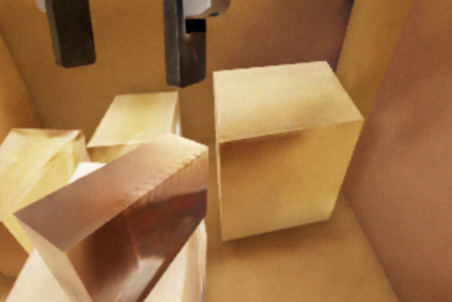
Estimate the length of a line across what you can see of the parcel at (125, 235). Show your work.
Real size ~ 12.5 cm
Endpoints: (57, 281), (207, 181)
Apparent size = sqrt((207 - 57)**2 + (281 - 181)**2) = 180 px
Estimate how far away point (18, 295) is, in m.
0.222
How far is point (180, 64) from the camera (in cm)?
11.0
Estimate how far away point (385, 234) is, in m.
0.361
